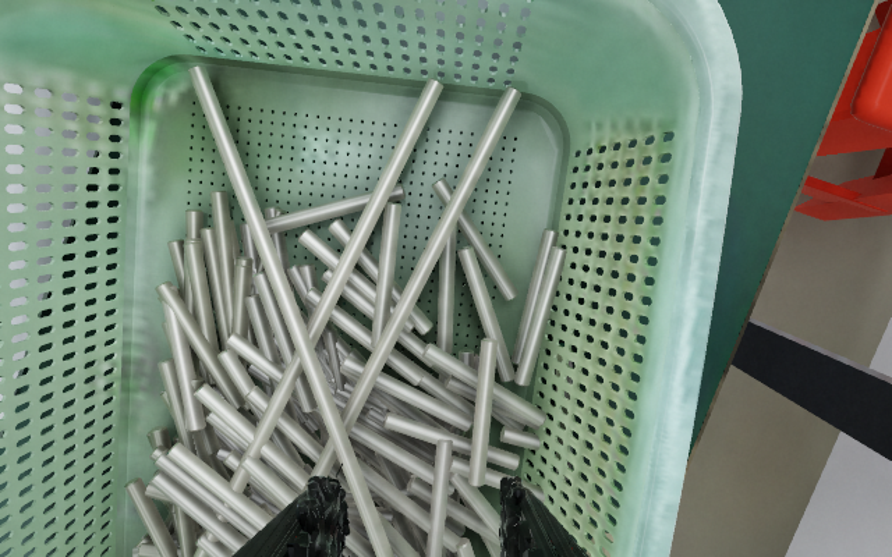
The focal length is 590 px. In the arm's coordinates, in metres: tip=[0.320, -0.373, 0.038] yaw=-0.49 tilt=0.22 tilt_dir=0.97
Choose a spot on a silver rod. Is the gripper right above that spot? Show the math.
Silver rod: pixel (406, 148)
Where the gripper would land: (426, 326)
Offset right in the image: about -0.008 m
Offset up in the image: about 0.067 m
Image right, in the arm's axes = (cos(yaw), sin(yaw)) = (cos(-0.49), sin(-0.49)) = (0.882, -0.471)
Image up, in the arm's axes = (-sin(yaw), cos(yaw)) = (0.471, 0.882)
Move = offset right * image right + offset up * image up = -0.008 * (0.882, -0.471) + 0.067 * (0.471, 0.882) = (0.025, 0.063) m
New position = tip + move = (0.320, -0.373) + (0.025, 0.063) = (0.345, -0.310) m
Distance to move = sqrt(0.025^2 + 0.063^2) = 0.068 m
Lined up (within 0.02 m)? 0.068 >= 0.02, so no
